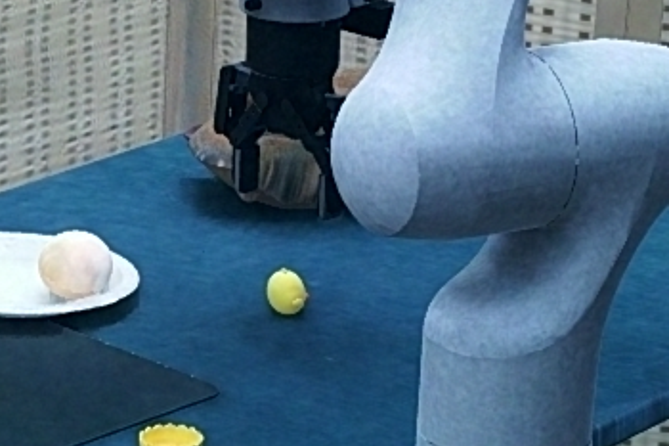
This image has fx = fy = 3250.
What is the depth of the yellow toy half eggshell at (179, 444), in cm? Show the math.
True size ≈ 4.5 cm
Endpoints: (140, 444), (202, 444)
Size in the image = 202 - 140 = 62 px
Depth = focal length × true size / size in the image = 3250 × 4.5 / 62 = 235.9 cm
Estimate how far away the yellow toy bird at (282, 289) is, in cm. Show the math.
True size ≈ 3.5 cm
Endpoints: (271, 277), (301, 308)
Size in the image = √((301 - 271)² + (308 - 277)²) = 43 px
Depth = focal length × true size / size in the image = 3250 × 3.5 / 43 = 264.5 cm
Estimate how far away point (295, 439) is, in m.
2.438
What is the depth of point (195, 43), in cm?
353.3
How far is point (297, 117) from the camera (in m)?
2.576
